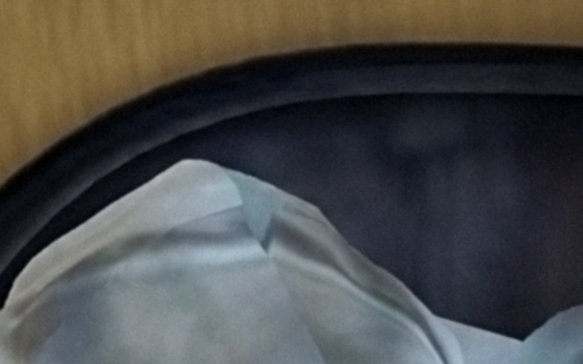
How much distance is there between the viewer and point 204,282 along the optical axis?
0.144 m

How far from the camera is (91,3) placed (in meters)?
0.308

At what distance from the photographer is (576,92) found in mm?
281

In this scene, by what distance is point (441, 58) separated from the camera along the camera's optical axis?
26.6 centimetres

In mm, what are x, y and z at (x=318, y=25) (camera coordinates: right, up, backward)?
(8, 42, -311)

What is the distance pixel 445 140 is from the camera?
0.932 feet

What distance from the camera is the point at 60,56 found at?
309mm

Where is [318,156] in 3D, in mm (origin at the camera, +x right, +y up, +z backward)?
(7, 6, -290)

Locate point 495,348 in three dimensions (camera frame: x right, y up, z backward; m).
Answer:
(0.034, -0.028, -0.189)

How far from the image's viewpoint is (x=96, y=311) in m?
0.150

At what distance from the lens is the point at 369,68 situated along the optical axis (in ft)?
0.880

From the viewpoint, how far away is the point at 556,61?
0.265 m
